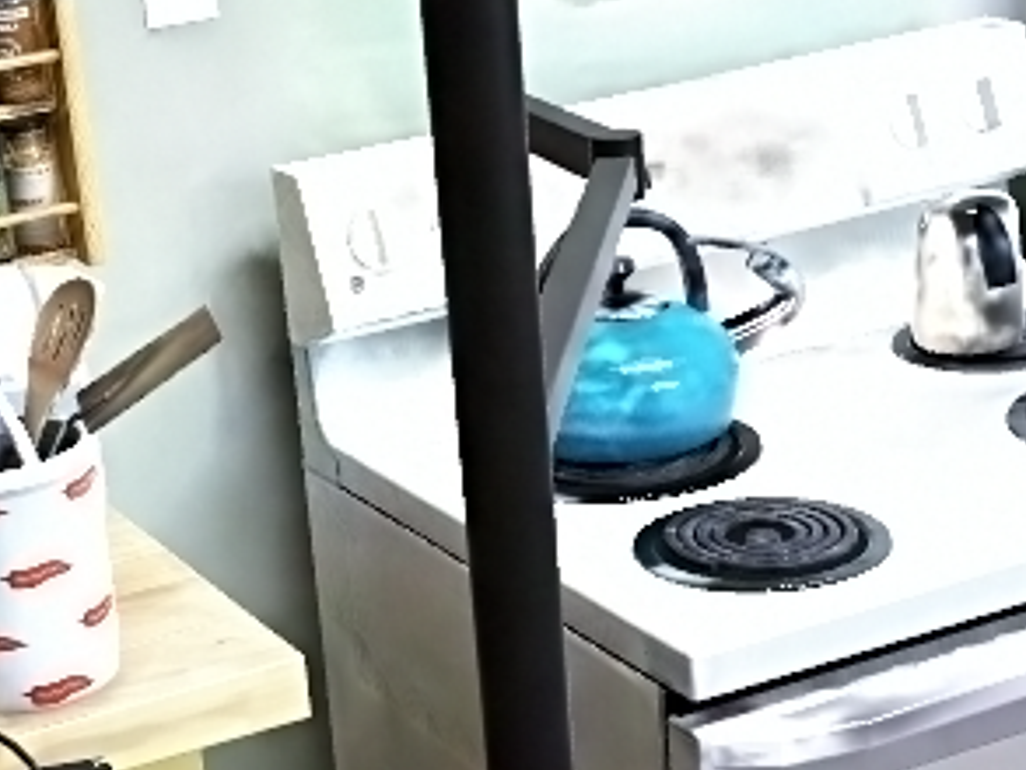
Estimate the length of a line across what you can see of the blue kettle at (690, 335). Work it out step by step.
Actual span ≈ 19.8 cm
Endpoints: (650, 457), (722, 238)
Span in the image = √((722 - 650)² + (457 - 238)²) = 231 px
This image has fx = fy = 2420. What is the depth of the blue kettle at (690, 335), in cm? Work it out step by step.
Distance from the camera = focal length · actual span / span in the image = 2420 · 19.8 / 231 = 207.4 cm
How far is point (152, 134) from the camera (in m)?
2.14
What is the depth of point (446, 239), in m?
0.80
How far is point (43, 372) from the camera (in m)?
1.71
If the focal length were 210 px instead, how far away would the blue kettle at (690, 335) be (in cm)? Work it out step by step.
Distance from the camera = focal length · actual span / span in the image = 210 · 19.8 / 231 = 18.0 cm
